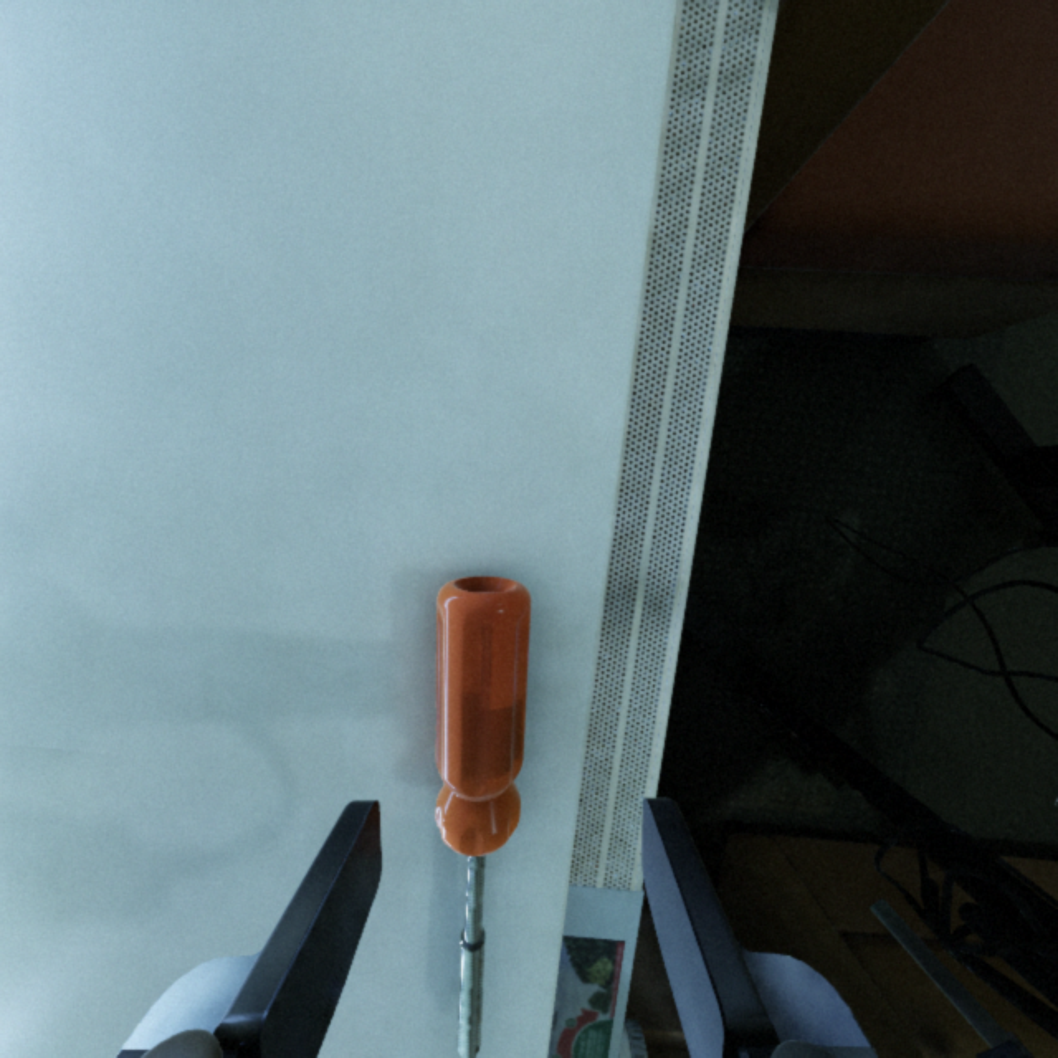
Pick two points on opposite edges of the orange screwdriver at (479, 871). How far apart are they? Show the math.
Actual size ≈ 17.8 cm
Endpoints: (478, 1051), (483, 577)
Apparent size = √((483 − 478)² + (1051 − 577)²) = 474 px
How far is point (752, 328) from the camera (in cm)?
80.5
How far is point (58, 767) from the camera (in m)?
0.144
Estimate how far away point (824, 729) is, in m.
0.713
